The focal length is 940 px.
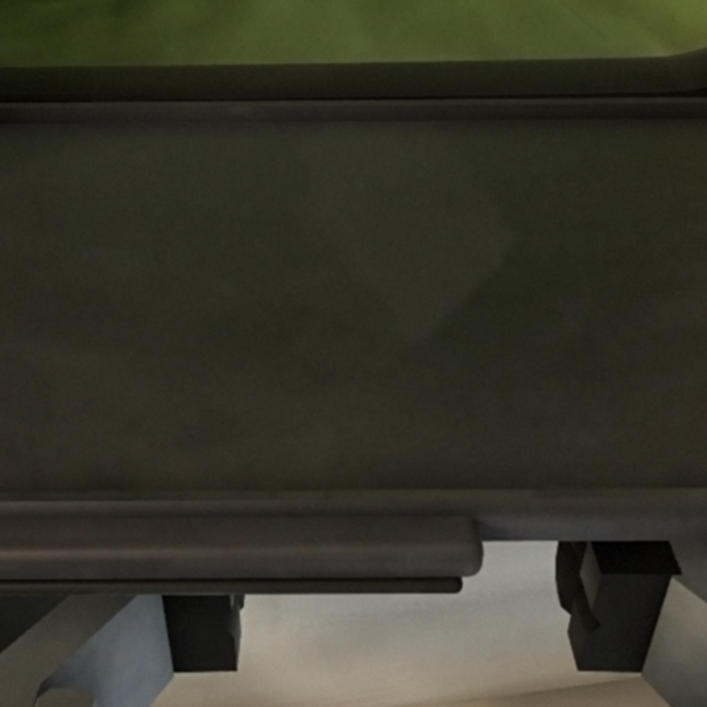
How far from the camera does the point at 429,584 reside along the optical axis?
0.091 metres

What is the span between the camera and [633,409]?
0.368 feet

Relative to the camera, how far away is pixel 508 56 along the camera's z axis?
0.218 meters

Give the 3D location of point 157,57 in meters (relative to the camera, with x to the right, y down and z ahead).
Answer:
(-0.044, -0.066, 0.219)

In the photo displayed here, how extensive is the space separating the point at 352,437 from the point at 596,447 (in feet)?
0.090

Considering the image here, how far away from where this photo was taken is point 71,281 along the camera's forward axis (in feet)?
0.453

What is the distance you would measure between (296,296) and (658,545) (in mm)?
59

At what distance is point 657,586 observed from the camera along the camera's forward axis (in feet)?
0.359

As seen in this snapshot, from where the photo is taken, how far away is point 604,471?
0.336 feet

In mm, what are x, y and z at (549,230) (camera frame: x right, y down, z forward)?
(31, -19, 153)

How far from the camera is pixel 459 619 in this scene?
2.159 feet

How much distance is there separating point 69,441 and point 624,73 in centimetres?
14.9

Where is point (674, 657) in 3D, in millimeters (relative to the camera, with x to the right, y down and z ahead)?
(39, 37, 111)

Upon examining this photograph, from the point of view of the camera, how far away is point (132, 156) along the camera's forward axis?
179 mm

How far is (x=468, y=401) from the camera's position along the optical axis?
0.113m

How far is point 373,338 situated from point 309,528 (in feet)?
0.130

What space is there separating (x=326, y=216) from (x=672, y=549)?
3.03 inches

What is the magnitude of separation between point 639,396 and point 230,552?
0.055 meters
